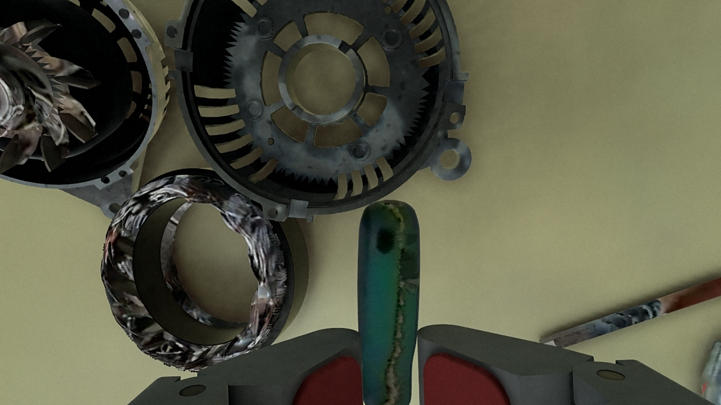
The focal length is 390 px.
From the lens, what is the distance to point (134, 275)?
0.252 metres

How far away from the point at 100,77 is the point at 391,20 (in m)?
0.165

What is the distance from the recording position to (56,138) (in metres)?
0.215

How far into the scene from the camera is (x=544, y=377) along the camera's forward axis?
98 millimetres

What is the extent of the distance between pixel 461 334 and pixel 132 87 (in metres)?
0.248

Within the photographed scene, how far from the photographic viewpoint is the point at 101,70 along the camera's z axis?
215mm

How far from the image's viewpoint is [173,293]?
0.912 ft

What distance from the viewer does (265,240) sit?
8.45 inches

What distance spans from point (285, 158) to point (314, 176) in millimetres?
20

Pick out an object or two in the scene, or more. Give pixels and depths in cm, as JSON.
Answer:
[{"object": "thin extension bar", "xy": [602, 323], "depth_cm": 22.4}, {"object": "stator ring", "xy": [133, 301], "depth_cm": 24.7}]

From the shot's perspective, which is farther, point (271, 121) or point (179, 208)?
point (179, 208)

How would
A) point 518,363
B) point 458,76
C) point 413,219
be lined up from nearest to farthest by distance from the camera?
1. point 518,363
2. point 413,219
3. point 458,76

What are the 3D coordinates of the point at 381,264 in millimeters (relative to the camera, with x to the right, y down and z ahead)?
(7, 20, 127)

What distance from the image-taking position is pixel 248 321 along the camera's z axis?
278 mm

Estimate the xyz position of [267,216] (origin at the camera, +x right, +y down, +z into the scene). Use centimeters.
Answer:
(-5.0, 0.8, 20.6)

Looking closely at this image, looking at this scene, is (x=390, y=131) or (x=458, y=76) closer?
(x=458, y=76)

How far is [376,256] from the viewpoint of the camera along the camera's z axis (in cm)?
12.8

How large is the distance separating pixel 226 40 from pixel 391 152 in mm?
115
